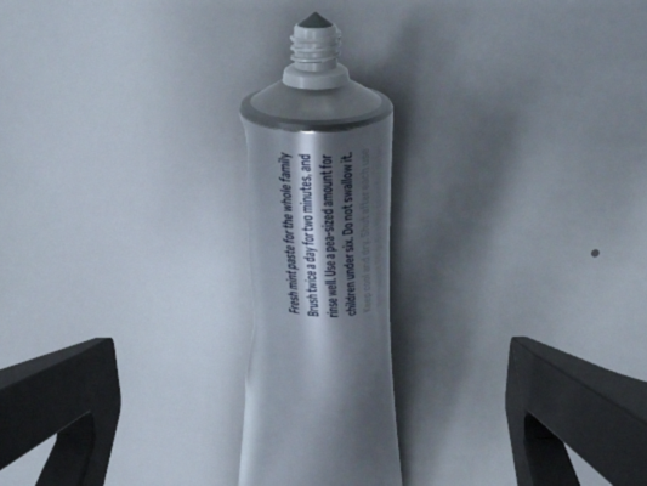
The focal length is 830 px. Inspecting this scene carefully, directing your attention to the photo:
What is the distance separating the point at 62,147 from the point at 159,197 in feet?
0.087

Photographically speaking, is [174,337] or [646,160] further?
[174,337]

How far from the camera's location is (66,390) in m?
0.120

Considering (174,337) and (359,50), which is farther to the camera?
(174,337)

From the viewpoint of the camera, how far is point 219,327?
22.4 cm

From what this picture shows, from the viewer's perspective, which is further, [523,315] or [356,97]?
[523,315]

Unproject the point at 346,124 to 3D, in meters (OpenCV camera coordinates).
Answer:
(0.005, -0.024, 0.168)

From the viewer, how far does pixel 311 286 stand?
185 mm

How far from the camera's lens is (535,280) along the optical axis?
0.708ft

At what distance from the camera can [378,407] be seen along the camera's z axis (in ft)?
0.676

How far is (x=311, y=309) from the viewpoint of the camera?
0.617ft

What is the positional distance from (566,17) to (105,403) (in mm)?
135

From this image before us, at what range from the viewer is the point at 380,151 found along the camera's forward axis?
0.176 m

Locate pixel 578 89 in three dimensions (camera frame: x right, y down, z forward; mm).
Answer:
(62, -37, 200)

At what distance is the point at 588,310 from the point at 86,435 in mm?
138

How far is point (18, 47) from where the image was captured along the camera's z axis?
0.662 feet

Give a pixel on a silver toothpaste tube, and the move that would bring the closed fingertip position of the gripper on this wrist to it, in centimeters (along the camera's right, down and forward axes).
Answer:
(302, 137), offset (-0.2, -4.3, 2.3)

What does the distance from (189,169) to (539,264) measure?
9.3 centimetres
